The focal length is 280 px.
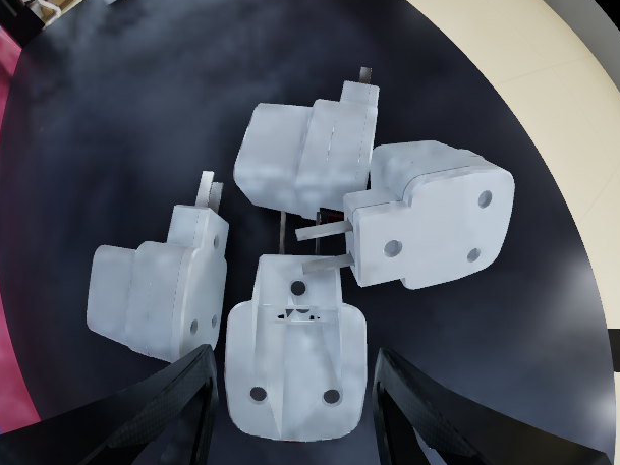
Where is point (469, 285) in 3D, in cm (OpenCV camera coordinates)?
(8.3, 2.7, 12.8)

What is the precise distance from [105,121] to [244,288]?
0.149 m

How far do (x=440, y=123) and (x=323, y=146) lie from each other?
9.5cm

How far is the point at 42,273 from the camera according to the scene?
0.406 feet

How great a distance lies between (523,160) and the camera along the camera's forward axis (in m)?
0.143

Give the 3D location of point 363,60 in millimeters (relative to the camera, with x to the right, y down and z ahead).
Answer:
(35, -110, 154)

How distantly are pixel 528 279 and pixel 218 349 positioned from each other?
0.571ft

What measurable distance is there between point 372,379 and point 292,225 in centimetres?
8.3

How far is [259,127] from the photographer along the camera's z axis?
10.0cm

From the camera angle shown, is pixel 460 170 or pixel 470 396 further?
pixel 470 396

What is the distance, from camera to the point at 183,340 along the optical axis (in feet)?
0.270

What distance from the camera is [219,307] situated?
0.388 feet

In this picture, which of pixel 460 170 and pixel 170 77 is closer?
pixel 460 170

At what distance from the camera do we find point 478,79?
15.5cm

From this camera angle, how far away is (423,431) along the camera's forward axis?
0.161ft

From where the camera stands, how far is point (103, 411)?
0.125ft

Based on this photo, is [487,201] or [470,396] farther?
[470,396]

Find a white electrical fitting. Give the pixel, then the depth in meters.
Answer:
(280, 384), 0.076 meters
